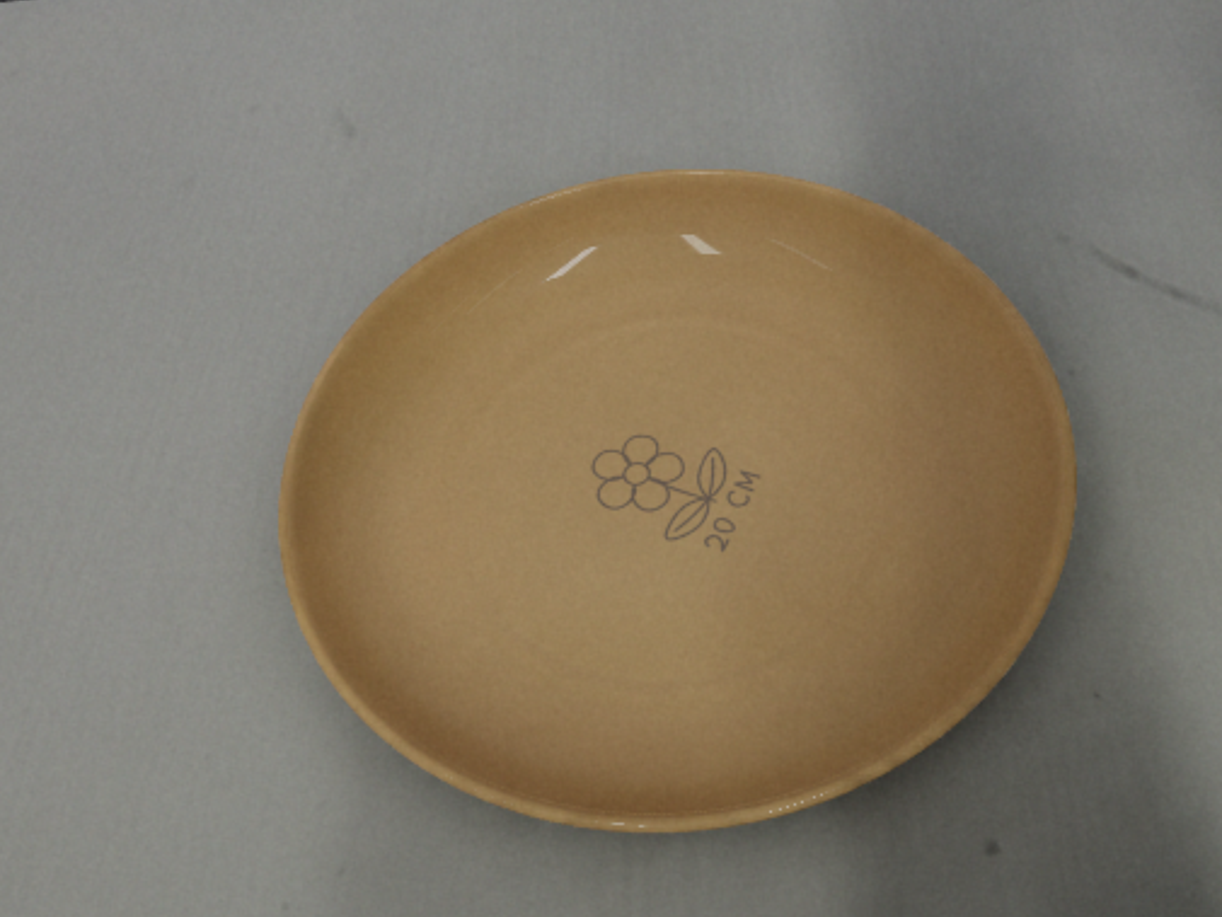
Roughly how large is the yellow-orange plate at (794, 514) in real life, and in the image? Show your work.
True size ≈ 19.9 cm
Edge pixels: (278, 500), (1076, 500)
Size in the image = 1076 - 278 = 798 px
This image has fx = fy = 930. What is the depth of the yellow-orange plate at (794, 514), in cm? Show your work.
Depth = focal length × true size / size in the image = 930 × 19.9 / 798 = 23.2 cm
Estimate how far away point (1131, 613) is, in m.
0.23
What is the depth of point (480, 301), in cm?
29.1
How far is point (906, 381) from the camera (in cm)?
26.5
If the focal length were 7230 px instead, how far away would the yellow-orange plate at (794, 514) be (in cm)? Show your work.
Depth = focal length × true size / size in the image = 7230 × 19.9 / 798 = 180.3 cm
